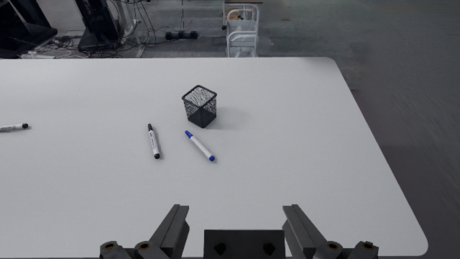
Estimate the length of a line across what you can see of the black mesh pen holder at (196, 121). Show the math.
True size ≈ 12.7 cm
Opposite edges: (198, 126), (199, 84)
Apparent size = √((199 - 198)² + (126 - 84)²) = 42 px
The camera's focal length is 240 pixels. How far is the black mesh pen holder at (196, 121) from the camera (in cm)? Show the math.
Depth = focal length × true size / apparent size = 240 × 12.7 / 42 = 72.6 cm
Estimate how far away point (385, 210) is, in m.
0.57
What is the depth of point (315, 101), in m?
0.83
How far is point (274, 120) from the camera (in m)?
0.77
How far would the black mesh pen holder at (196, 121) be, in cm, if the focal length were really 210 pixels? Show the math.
Depth = focal length × true size / apparent size = 210 × 12.7 / 42 = 63.5 cm
